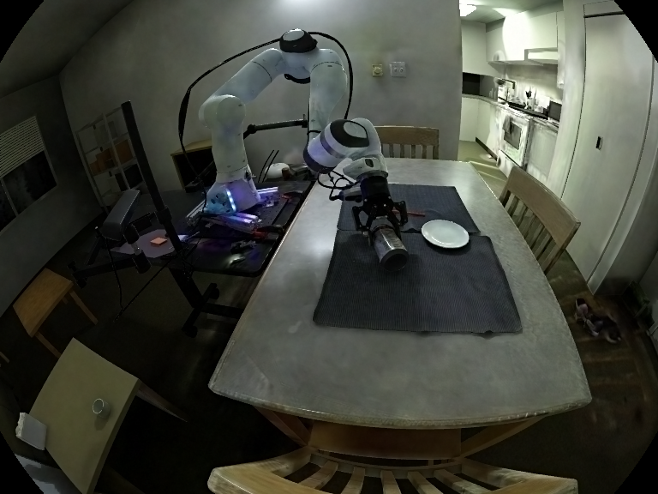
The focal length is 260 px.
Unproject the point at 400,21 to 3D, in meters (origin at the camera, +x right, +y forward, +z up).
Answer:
(0.521, 1.339, 1.637)

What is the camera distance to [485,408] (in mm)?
313

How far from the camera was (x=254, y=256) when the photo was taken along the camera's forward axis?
2.403 ft

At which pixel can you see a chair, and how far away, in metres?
(525, 188), 0.736 metres

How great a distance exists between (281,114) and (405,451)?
2.314 m

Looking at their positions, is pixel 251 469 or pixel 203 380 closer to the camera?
pixel 251 469

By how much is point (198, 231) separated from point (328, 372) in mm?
705

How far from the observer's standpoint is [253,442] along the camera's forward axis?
87.6 centimetres

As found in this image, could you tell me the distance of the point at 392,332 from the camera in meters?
0.468

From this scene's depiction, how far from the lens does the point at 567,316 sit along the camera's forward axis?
1.124m

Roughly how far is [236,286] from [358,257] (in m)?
1.287

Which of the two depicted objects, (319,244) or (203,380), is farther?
(203,380)

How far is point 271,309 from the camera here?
543mm

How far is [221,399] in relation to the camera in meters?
1.050

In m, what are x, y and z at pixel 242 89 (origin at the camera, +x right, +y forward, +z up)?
(-0.271, 0.684, 0.495)

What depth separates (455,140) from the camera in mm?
1812

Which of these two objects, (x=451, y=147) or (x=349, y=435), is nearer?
(x=349, y=435)

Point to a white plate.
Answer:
[445,228]

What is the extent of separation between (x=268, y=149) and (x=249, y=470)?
2.369 meters
